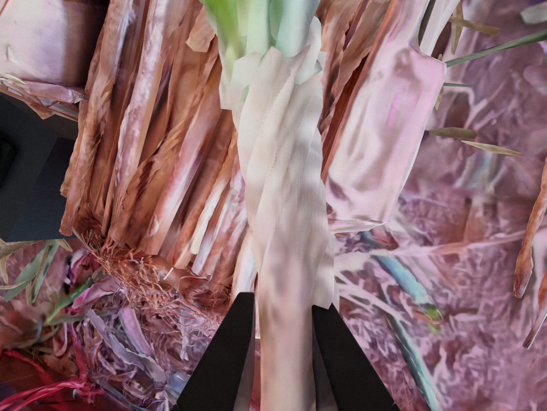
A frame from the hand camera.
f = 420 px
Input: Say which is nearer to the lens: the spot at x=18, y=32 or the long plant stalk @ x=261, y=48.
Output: Looks like the long plant stalk @ x=261, y=48.
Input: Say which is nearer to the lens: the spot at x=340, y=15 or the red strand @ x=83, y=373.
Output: Looks like the spot at x=340, y=15.
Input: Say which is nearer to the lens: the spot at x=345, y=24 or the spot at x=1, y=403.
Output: Looks like the spot at x=345, y=24.
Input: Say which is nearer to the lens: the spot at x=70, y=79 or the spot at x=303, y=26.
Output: Looks like the spot at x=303, y=26.
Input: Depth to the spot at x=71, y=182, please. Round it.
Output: The spot at x=71, y=182 sits about 34cm away.
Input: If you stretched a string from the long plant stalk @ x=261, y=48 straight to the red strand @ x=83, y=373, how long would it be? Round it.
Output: That's roughly 55cm.
